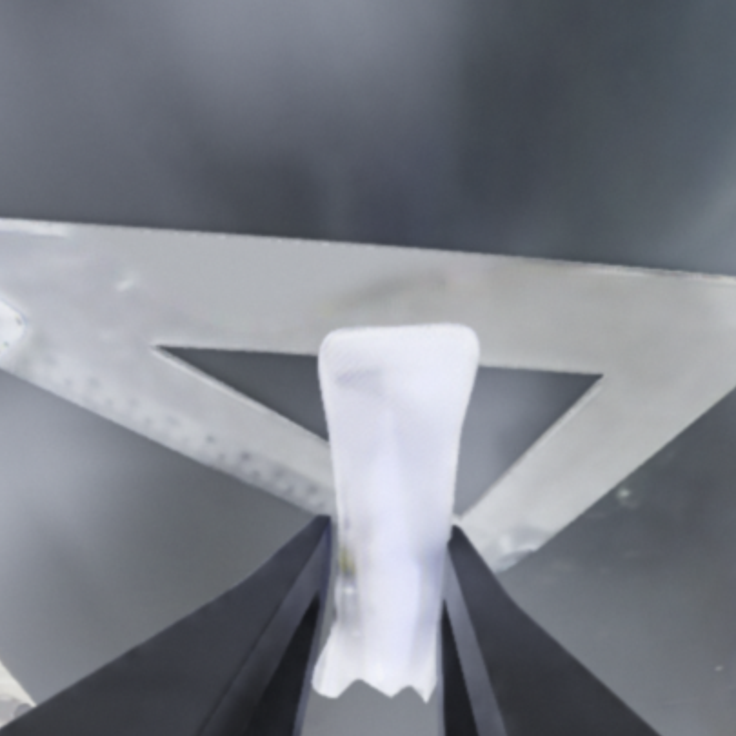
**Question:** Based on the hand-eye camera, up or down to aim at the translucent grey set square @ 77,282?
**Answer:** up

**Question:** Which side would I find the translucent grey set square @ 77,282 on relative to my fingers, left or right?
**Answer:** left

**Question:** Give the depth of the translucent grey set square @ 77,282 relative to the camera. [cm] A rough figure will do.
**Answer:** about 12 centimeters

